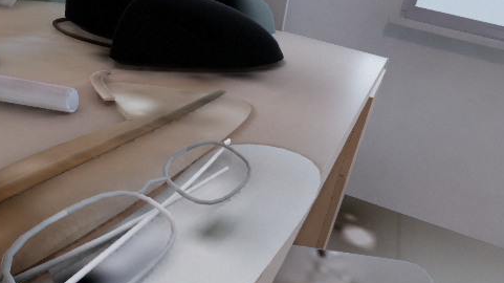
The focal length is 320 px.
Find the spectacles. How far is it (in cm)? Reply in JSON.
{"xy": [139, 222], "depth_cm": 12.9}
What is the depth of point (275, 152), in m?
0.219
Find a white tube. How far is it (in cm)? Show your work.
Pixel: (69, 99)
Endpoints: (14, 103), (19, 78)
Size in pixels = sqrt((19 - 14)**2 + (103 - 78)**2) = 25 px
Real size ~ 1.6 cm
Depth = focal length * real size / size in pixels = 320 * 1.6 / 25 = 20.5 cm
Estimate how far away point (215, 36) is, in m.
0.388
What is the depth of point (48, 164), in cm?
14.6
